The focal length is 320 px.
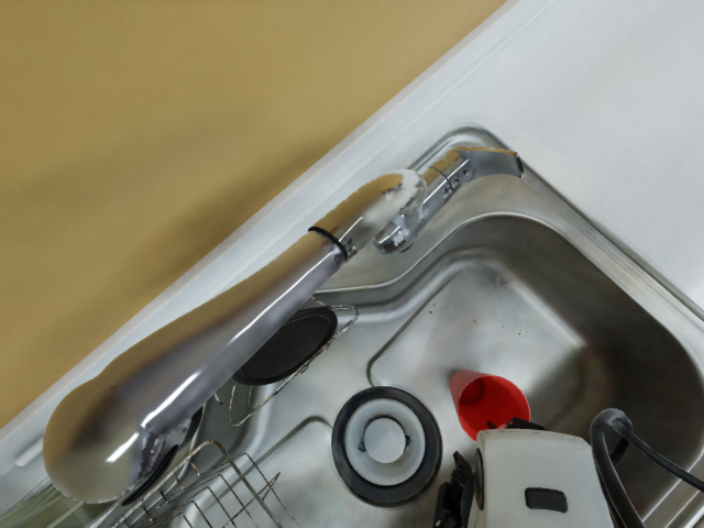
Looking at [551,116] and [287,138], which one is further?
[551,116]

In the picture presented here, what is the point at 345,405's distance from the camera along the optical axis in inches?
22.61

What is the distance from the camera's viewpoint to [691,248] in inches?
15.18

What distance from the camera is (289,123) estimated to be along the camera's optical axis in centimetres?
29.4

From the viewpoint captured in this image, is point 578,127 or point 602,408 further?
point 602,408

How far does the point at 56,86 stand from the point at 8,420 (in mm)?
384

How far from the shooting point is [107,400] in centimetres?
12.5

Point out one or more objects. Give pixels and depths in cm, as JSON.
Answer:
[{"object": "large wire dish rack", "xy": [252, 491], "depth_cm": 37.7}, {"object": "sink drain cover", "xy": [398, 442], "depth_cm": 56.8}]

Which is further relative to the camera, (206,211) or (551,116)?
(551,116)

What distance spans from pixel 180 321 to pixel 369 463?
1.808 feet

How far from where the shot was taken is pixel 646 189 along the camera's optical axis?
404 millimetres

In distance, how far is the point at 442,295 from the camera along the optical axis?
0.585m

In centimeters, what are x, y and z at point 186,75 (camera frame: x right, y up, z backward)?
(-10.2, 11.6, -19.5)

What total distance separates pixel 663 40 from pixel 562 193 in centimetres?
27.8

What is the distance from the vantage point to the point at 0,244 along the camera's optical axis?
0.638 ft

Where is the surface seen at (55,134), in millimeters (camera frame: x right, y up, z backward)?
(-159, 70, -171)

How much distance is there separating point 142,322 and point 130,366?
0.269 metres

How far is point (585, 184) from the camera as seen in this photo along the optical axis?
411mm
